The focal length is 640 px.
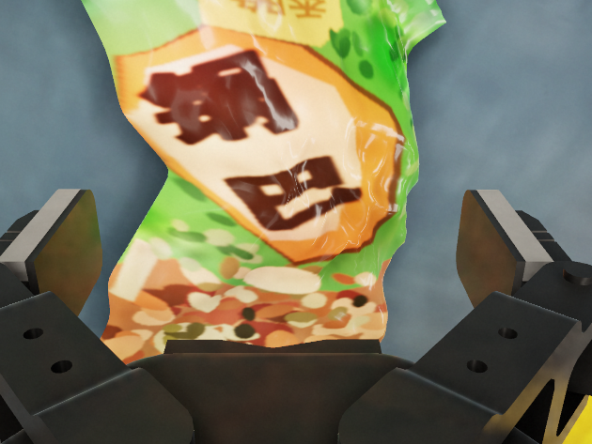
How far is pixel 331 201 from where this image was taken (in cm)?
17.4

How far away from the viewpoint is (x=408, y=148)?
0.562ft

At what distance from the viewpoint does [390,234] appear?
0.181m

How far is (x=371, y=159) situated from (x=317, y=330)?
2.40 inches

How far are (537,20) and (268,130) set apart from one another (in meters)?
0.089

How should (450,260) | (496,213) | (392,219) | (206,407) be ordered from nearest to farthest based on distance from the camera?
(206,407) → (496,213) → (392,219) → (450,260)

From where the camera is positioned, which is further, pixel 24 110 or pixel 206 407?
pixel 24 110

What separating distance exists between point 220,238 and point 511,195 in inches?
3.88

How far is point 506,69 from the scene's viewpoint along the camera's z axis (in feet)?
0.640

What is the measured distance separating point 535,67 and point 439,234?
61 millimetres

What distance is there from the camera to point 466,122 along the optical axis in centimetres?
20.2

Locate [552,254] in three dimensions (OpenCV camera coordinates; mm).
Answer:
(50, 6, 124)

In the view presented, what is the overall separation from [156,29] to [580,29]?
0.403ft

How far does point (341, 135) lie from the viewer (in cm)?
16.4

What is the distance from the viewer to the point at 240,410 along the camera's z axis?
79mm

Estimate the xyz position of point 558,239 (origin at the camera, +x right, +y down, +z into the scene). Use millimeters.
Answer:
(90, 6, 220)

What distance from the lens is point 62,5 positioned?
7.29 inches

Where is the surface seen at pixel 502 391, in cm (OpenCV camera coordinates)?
(2.4, 1.9, 7.3)

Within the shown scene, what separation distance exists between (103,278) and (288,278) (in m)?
0.075

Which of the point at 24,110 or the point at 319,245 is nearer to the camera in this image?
the point at 319,245

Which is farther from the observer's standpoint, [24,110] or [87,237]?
[24,110]

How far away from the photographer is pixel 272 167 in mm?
168

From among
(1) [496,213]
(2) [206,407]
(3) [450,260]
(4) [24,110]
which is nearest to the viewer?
(2) [206,407]
